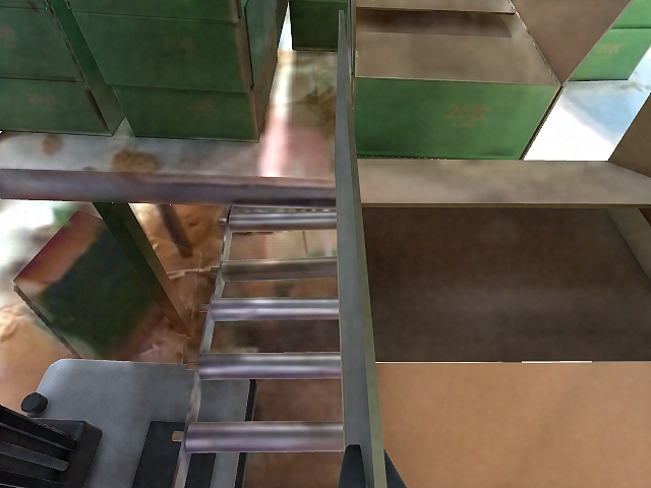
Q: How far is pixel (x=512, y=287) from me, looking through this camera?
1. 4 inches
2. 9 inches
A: 2.
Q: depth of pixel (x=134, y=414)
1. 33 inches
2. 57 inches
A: 1.
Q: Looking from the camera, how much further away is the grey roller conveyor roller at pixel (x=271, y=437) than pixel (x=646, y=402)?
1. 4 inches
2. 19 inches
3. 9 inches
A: 3.
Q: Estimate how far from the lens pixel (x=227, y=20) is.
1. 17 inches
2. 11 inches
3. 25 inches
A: 1.
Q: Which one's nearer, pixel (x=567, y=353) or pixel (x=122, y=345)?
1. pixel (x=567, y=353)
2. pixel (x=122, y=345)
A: 1.
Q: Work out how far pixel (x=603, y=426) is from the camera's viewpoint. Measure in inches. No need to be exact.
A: 5 inches
